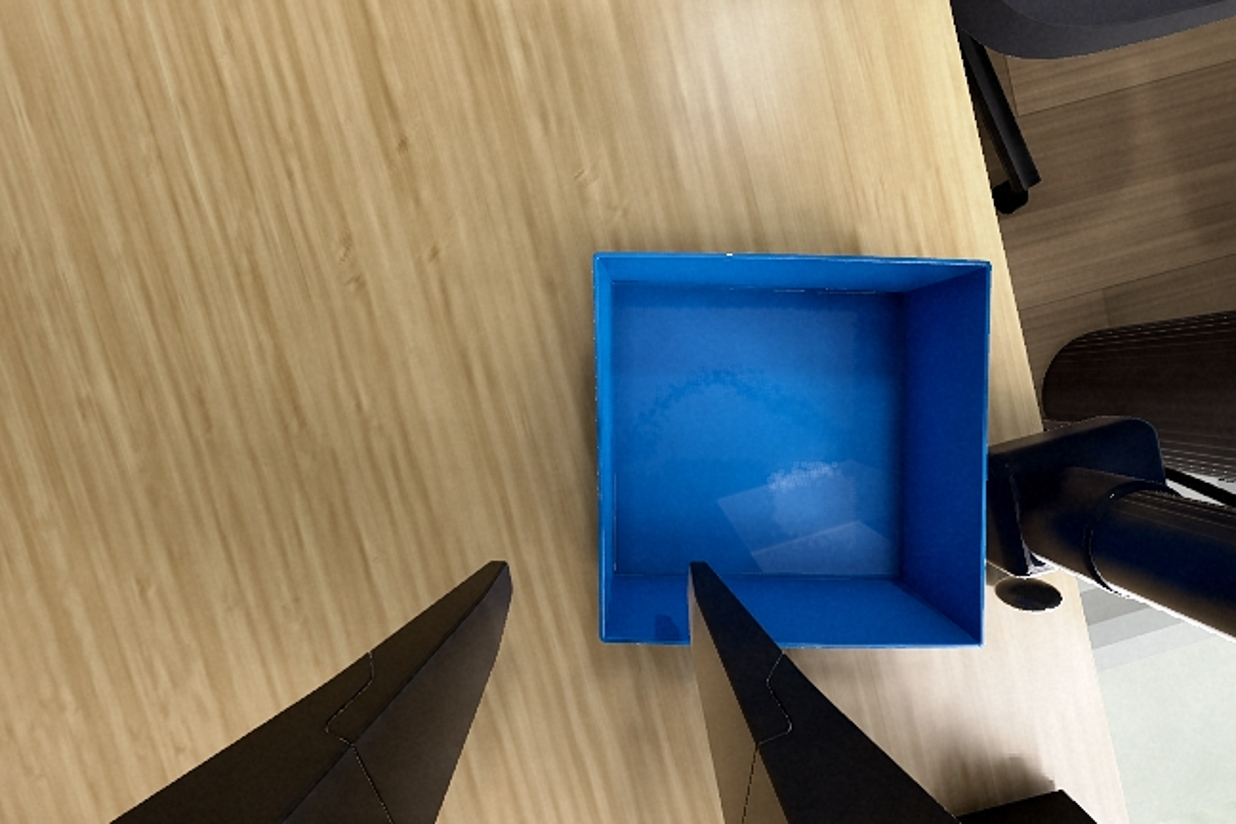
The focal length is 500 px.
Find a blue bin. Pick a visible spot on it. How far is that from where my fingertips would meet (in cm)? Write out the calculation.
Where the fingertips would meet: pixel (598, 572), depth ~ 11.9 cm
Blue bin: pixel (863, 504), depth ~ 18.3 cm
Forward = object depth - fingertip depth = 18.3 - 11.9 = 6.4 cm
Right of the fingertips ~ 8.9 cm
Down from the fingertips ~ -0.4 cm
Straight-line distance = sqrt(forward**2 + right**2 + down**2) = sqrt(6.4**2 + 8.9**2 + (-0.4)**2) = 11.0 cm
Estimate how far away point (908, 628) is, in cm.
15.0
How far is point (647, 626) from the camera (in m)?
0.147
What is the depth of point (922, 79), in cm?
17.8
